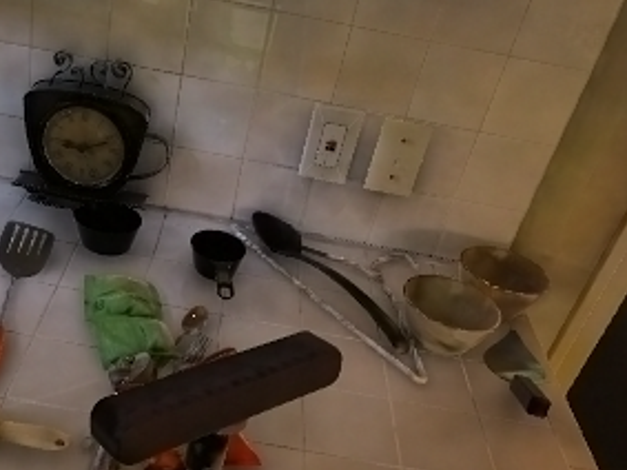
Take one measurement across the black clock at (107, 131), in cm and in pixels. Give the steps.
Actual size ~ 21.5 cm
Opposite edges: (24, 119), (168, 140)
Size in pixels = sqrt((168 - 24)**2 + (140 - 119)**2) = 146 px
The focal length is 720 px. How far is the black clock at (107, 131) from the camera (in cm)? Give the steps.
Distance = focal length * actual size / size in pixels = 720 * 21.5 / 146 = 106.0 cm
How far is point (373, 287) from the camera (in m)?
1.10
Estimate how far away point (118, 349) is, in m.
0.85
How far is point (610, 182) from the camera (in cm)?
109.8
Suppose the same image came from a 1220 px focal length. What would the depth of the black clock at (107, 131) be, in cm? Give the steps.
Distance = focal length * actual size / size in pixels = 1220 * 21.5 / 146 = 179.7 cm
